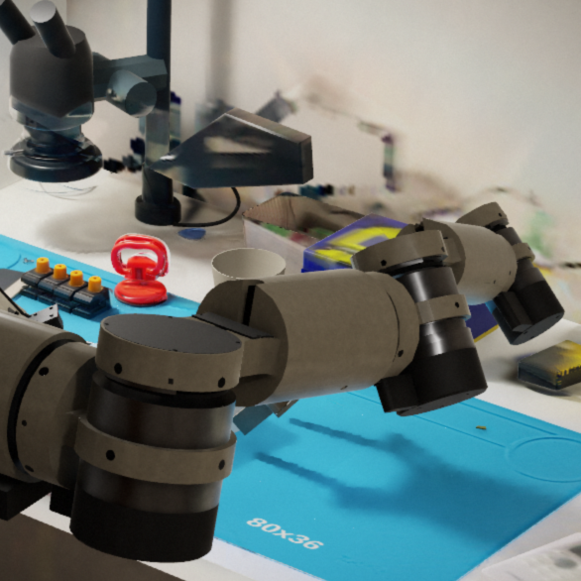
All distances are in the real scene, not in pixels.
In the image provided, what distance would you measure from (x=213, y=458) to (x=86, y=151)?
1051mm

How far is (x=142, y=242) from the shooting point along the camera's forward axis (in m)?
3.168

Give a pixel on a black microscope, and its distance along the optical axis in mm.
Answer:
(54,61), 3202 mm

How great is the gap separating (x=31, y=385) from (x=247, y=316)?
181 mm

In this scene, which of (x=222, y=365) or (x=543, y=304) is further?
(x=543, y=304)

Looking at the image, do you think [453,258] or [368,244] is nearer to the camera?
[453,258]

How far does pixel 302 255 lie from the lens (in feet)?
10.622

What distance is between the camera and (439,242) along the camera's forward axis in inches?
98.79

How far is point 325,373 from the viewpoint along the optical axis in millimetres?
2364

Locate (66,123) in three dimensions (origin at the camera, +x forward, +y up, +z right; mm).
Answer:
(3233, 175, -234)

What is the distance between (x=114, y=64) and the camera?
10.739 feet

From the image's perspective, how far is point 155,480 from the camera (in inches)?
88.59

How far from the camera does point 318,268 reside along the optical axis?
311.7cm

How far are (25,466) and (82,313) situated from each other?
2.759ft

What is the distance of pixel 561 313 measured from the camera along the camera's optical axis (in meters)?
2.733

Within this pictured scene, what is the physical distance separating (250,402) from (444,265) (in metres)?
0.297

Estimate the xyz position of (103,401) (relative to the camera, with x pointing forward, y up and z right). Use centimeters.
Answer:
(226.3, -8.1, -13.7)

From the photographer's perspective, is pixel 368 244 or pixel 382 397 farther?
pixel 368 244

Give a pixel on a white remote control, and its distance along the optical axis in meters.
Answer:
(529,574), 2.685 meters

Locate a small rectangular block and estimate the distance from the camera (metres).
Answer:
(561, 367), 3.042 metres

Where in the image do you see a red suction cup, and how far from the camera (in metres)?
(136,271), 3.189 metres
